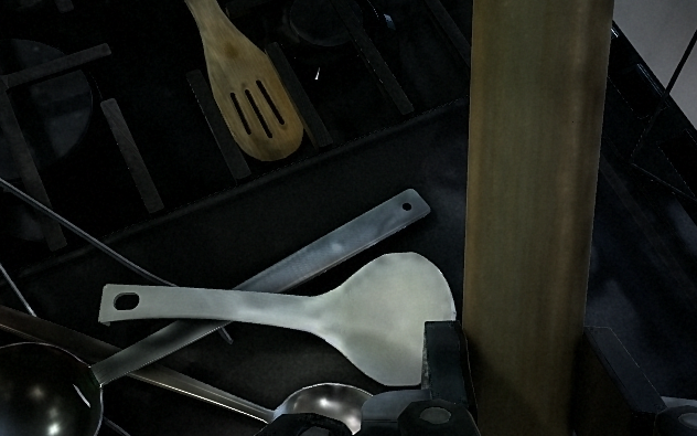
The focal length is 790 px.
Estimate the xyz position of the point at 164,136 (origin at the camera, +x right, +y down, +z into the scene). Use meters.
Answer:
(-0.133, -0.059, 0.576)

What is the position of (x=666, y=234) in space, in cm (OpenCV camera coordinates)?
(20.4, 1.1, 50.8)

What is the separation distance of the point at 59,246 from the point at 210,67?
184 millimetres

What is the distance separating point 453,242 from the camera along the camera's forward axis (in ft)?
1.616

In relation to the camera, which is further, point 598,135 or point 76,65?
point 76,65

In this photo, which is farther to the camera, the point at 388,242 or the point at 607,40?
the point at 388,242

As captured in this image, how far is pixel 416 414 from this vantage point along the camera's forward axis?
0.392ft

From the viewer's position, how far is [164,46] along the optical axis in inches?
23.37

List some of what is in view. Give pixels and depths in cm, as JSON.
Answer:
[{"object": "thin power adapter cable", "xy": [685, 57], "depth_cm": 52.5}, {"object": "light grey utensil", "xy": [353, 311], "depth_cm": 45.9}]

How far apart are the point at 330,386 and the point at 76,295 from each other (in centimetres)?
15.5

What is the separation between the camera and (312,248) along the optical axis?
0.466 meters

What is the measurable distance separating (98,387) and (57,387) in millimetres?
32

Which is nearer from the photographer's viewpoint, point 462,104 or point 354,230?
point 354,230

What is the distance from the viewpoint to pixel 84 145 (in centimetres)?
52.9

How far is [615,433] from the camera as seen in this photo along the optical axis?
135 millimetres

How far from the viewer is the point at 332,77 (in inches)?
23.23

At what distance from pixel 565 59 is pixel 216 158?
1.495ft

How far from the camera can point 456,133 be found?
52.7 centimetres
